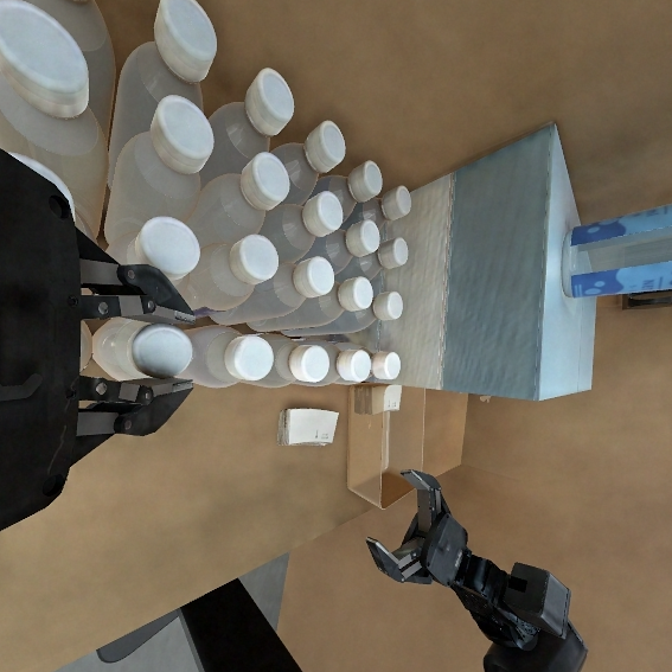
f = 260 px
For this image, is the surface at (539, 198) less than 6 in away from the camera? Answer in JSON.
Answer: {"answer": false}
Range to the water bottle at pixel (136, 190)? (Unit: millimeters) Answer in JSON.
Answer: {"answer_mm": 172}
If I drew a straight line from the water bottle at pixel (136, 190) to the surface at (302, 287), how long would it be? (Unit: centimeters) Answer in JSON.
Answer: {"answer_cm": 13}
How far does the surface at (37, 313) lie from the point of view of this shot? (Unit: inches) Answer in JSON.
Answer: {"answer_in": 2}
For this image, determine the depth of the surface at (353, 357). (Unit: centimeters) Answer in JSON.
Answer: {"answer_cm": 26}
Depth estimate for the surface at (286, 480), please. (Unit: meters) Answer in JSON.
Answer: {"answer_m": 0.43}
